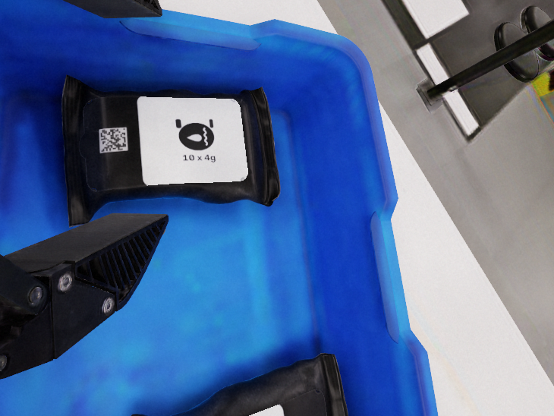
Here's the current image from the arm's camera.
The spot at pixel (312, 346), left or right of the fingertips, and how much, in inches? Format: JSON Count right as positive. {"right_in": 2.6}
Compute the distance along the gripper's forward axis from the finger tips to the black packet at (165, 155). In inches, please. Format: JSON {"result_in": 1.7}
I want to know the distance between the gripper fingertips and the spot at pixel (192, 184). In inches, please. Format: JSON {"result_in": 2.5}
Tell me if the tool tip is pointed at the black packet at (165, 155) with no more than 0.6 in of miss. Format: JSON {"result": false}
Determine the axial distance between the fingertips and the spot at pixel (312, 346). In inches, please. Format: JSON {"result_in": 3.5}
